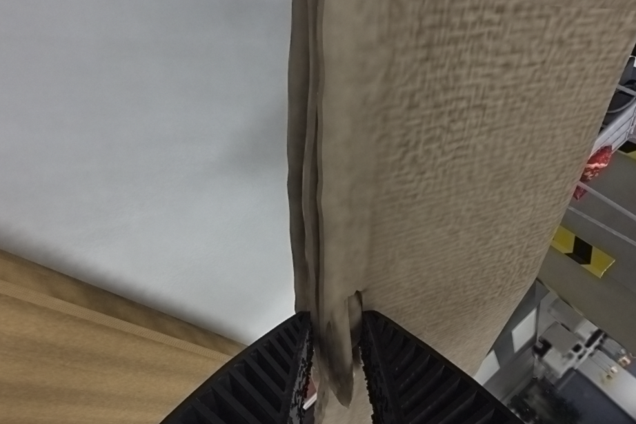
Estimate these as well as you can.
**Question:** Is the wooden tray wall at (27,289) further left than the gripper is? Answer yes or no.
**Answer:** yes

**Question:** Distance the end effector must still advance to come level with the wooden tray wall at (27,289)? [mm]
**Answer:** 89

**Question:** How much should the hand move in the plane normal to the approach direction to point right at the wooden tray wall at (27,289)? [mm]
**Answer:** left: 183, then down: 78

